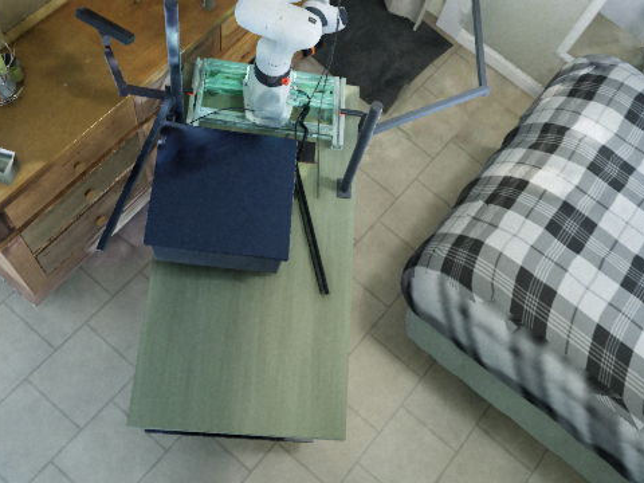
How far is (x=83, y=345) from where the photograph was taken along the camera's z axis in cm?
276.6

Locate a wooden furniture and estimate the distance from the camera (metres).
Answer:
(36, 236), 2.409 metres

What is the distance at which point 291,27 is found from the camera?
79.26 inches

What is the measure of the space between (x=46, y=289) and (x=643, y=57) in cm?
282.5

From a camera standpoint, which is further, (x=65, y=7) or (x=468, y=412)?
(x=468, y=412)

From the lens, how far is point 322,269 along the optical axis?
85.32 inches

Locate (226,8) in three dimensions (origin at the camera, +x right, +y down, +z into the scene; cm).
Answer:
(-32.4, -78.8, 239.0)

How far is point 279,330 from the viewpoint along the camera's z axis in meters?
2.099

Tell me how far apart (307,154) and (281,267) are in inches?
16.10

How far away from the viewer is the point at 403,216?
317.0cm

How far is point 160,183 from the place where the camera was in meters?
2.023

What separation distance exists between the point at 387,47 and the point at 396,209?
89.0cm

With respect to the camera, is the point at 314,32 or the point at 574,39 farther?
the point at 574,39

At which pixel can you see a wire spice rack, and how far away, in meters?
[4,86], 2.159 meters

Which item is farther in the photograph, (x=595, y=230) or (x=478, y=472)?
(x=478, y=472)

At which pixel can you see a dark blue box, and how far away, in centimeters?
(223, 181), 205.4 centimeters

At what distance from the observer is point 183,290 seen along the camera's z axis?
210.2cm

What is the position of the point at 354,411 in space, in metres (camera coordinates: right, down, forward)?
(0.132, 0.681, 2.812)

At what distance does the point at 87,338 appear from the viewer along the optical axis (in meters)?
2.778

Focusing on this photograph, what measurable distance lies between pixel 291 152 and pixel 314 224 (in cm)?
25.7
